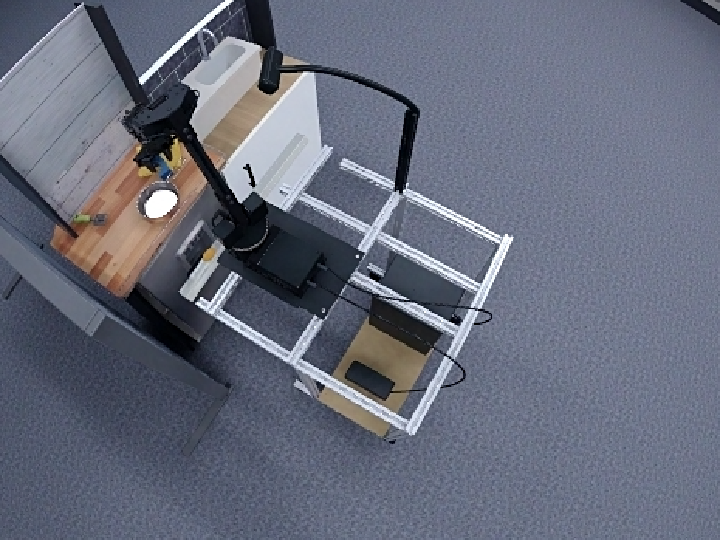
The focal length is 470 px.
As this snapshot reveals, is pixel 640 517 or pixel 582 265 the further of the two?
pixel 582 265

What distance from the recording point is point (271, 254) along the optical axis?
2.877ft

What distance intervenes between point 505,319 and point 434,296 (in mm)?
471

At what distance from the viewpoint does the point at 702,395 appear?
1416mm

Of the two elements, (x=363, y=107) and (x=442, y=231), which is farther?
(x=363, y=107)

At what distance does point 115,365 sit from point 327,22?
5.992ft

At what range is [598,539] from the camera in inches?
48.57

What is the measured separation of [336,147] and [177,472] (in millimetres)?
1310

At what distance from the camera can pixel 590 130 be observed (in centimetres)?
185.7

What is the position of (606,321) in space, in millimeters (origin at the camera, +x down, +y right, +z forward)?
(182, 895, 1524)

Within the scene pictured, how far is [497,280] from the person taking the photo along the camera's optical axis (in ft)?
5.16

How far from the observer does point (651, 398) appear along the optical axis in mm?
1416

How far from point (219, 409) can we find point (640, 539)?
1.51 m

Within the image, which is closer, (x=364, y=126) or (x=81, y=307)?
(x=81, y=307)

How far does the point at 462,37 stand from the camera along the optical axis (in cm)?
205.4

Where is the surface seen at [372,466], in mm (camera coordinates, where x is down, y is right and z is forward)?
(598, 45, 1333)

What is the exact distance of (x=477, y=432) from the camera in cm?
137.7
